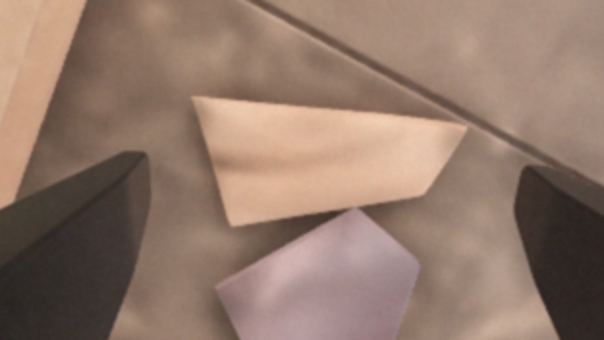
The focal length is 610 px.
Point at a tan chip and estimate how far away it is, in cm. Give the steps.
Location: (288, 147)
Edge pixels: (212, 160), (433, 180)
Size in pixels = sqrt((433 - 212)^2 + (180 - 160)^2) = 222 px
Physical size ≈ 4.9 cm
Depth = focal length * physical size / size in pixels = 610 * 4.9 / 222 = 13.5 cm
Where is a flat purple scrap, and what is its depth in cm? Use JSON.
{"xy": [288, 302], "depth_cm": 14.2}
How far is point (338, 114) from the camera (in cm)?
12.8
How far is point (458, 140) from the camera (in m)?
0.13
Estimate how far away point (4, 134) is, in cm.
10.2
